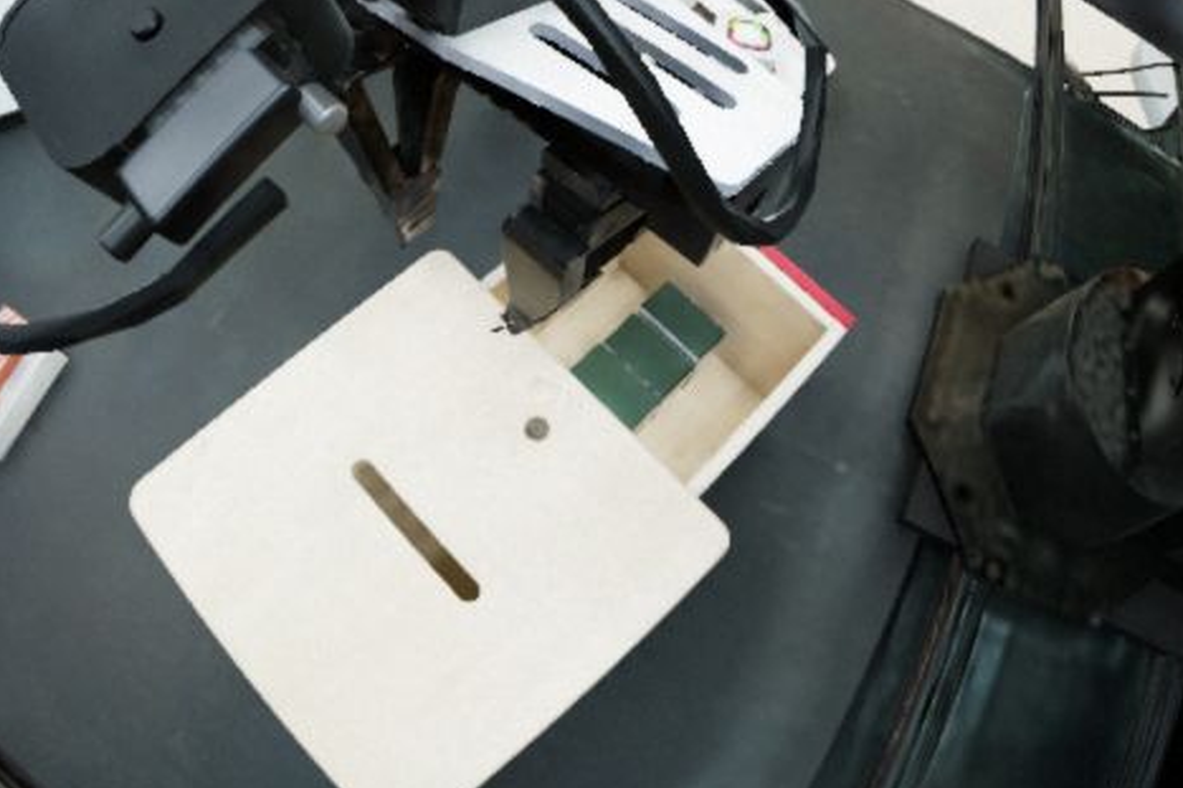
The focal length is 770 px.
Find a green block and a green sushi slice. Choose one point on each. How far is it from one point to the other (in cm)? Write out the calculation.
Green block: pixel (702, 335), depth ≈ 33.2 cm
Green sushi slice: pixel (634, 345), depth ≈ 33.1 cm
Gap across the image ≈ 3.1 cm
Depth gap = 33.2 − 33.1 = 0.1 cm
Straight-line distance = √(gap across the image² + depth gap²) = √(3.1² + 0.1²) = 3.1 cm
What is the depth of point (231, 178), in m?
0.094
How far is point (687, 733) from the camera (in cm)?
30.4
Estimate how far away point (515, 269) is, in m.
0.197
